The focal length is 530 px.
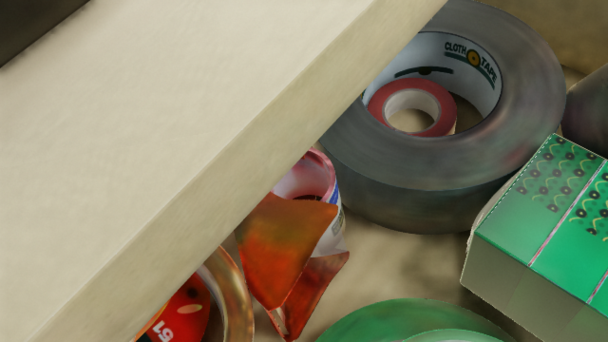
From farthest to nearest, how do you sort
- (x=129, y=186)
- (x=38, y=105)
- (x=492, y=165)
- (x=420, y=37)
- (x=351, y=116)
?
1. (x=420, y=37)
2. (x=351, y=116)
3. (x=492, y=165)
4. (x=38, y=105)
5. (x=129, y=186)

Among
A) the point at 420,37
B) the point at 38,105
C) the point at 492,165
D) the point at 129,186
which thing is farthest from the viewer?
the point at 420,37

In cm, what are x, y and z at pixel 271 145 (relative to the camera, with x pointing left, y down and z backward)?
(1.0, -0.8, -16.6)

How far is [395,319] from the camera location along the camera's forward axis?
0.243 meters

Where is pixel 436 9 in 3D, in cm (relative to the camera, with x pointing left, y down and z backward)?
(-5.4, -6.5, -21.3)

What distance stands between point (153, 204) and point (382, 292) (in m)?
0.169

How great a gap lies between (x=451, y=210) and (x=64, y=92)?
186mm

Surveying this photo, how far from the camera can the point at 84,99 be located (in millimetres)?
166

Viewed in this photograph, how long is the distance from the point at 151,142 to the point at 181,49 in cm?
3.7

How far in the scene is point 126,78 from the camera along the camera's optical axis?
16.9cm

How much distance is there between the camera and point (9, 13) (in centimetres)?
17.1

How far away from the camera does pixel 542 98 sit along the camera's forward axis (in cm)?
27.1

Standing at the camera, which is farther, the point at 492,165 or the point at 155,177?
the point at 492,165

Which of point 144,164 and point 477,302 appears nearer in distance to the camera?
point 144,164

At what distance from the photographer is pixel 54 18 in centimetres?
18.3

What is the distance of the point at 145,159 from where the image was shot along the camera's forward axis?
5.88 inches

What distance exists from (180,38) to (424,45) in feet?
0.603

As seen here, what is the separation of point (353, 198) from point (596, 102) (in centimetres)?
12.7

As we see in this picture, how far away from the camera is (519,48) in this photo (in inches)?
11.46

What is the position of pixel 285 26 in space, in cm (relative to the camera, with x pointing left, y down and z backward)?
(0.6, -4.7, -17.1)

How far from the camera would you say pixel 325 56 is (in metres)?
0.165

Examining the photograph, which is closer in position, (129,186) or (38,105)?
(129,186)

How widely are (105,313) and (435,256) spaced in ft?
0.620
